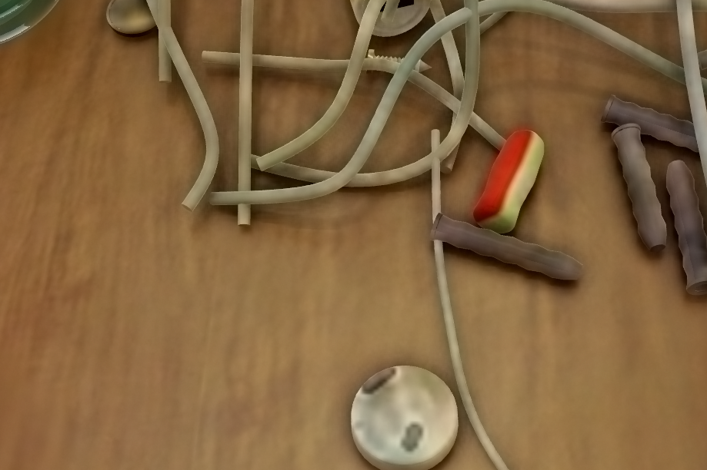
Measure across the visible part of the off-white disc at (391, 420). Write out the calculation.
True span ≈ 2.5 cm
Edge pixels: (351, 423), (457, 416)
Span in pixels = √((457 − 351)² + (423 − 416)²) = 106 px
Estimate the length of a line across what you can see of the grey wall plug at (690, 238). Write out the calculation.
True span ≈ 3.7 cm
Edge pixels: (672, 161), (704, 293)
Span in pixels = √((704 − 672)² + (293 − 161)²) = 136 px
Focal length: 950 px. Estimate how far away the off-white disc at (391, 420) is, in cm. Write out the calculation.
Distance from the camera = focal length × true span / span in pixels = 950 × 2.5 / 106 = 22.4 cm
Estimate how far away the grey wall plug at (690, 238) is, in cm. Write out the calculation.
Distance from the camera = focal length × true span / span in pixels = 950 × 3.7 / 136 = 25.8 cm
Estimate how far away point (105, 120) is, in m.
0.281
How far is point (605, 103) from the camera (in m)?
0.265
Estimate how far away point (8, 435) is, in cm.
24.4
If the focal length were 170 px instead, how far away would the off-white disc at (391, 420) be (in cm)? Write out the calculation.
Distance from the camera = focal length × true span / span in pixels = 170 × 2.5 / 106 = 4.0 cm
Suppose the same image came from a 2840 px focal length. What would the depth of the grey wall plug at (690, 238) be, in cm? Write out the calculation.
Distance from the camera = focal length × true span / span in pixels = 2840 × 3.7 / 136 = 77.3 cm
